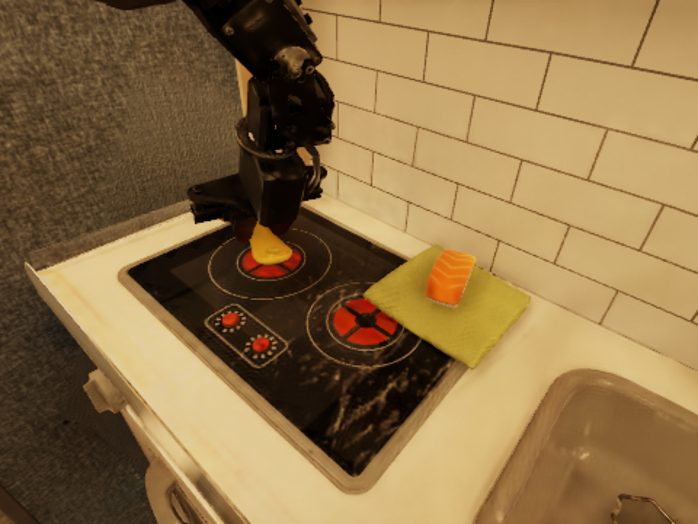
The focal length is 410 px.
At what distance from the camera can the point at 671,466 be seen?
261 millimetres

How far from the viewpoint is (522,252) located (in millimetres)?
341

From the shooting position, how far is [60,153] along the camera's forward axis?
1.556ft

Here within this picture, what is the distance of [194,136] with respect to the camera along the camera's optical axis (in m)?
0.575

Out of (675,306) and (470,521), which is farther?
(675,306)

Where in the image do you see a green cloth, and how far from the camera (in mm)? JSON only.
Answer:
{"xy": [492, 316], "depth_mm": 316}

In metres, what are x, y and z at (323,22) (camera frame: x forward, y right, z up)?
(0.382, -0.023, 0.222)

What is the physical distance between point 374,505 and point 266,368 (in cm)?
11.1

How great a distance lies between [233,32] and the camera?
0.180 meters

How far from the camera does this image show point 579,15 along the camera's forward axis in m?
0.242

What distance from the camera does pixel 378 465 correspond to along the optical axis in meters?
0.228

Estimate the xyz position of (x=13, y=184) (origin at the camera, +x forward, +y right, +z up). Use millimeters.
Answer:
(456, -348, 81)

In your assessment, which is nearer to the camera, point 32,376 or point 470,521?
point 470,521

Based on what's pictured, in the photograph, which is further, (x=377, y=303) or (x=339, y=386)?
(x=377, y=303)

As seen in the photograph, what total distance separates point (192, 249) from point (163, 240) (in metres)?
0.039

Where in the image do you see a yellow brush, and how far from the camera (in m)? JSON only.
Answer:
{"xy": [269, 245], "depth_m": 0.334}

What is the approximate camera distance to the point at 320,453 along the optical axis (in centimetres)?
23.4

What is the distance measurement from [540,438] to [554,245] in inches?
6.02

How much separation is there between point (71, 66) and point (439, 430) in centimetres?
50.7
